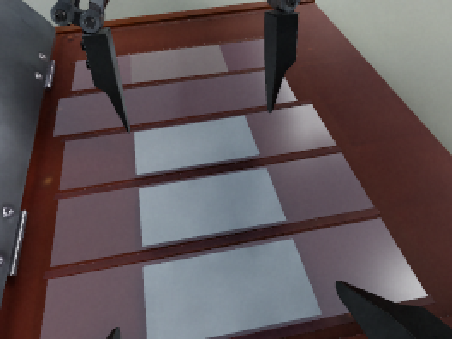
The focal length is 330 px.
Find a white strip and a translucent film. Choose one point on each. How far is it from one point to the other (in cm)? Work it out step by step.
White strip: pixel (228, 206), depth ≈ 17.9 cm
Translucent film: pixel (93, 158), depth ≈ 20.6 cm
Difference in the image plane ≈ 8.7 cm
Depth difference = 20.6 − 17.9 = 2.7 cm
Distance = √(difference in the image plane² + depth difference²) = √(8.7² + 2.7²) = 9.1 cm
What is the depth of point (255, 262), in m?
0.158
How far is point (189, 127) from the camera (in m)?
0.220
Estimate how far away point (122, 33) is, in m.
0.309
